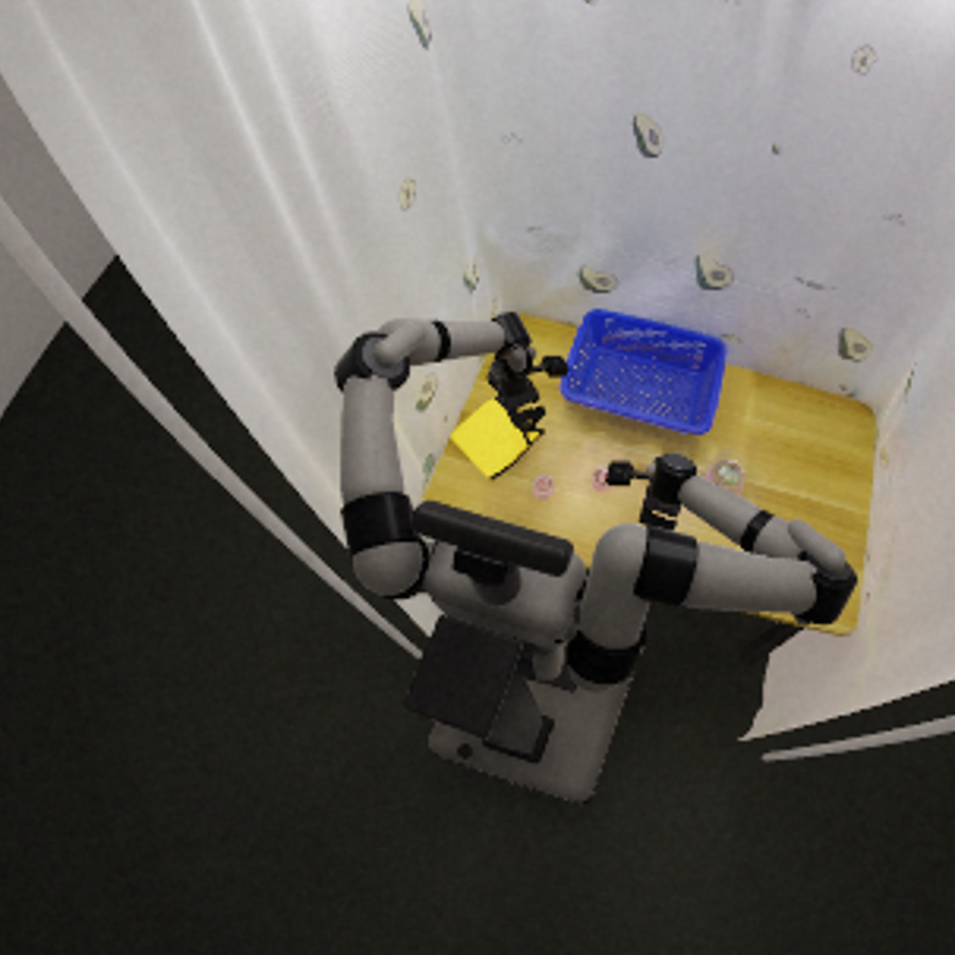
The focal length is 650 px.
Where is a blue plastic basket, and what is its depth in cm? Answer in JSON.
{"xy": [698, 382], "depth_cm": 144.3}
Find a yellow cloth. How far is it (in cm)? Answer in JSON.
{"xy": [480, 436], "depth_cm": 143.7}
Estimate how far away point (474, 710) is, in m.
0.698
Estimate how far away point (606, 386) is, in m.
1.478
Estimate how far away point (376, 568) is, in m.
0.710
